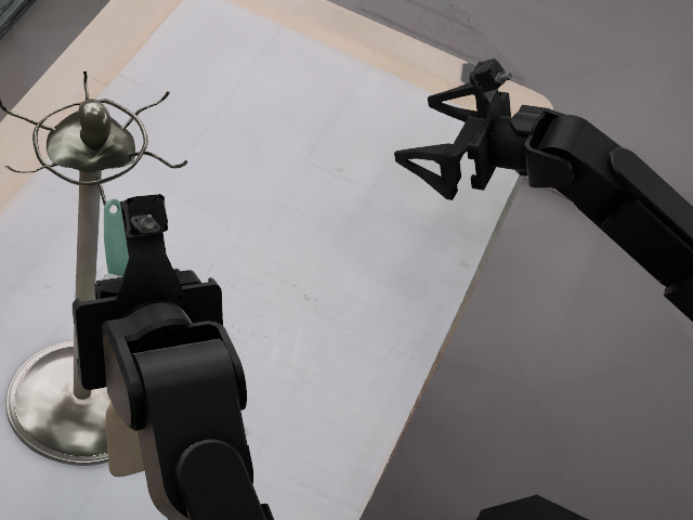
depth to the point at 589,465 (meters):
2.20
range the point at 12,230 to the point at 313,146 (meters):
0.39
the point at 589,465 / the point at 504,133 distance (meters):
0.91
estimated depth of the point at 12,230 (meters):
1.51
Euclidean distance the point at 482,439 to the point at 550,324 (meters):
0.29
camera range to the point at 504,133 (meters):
1.47
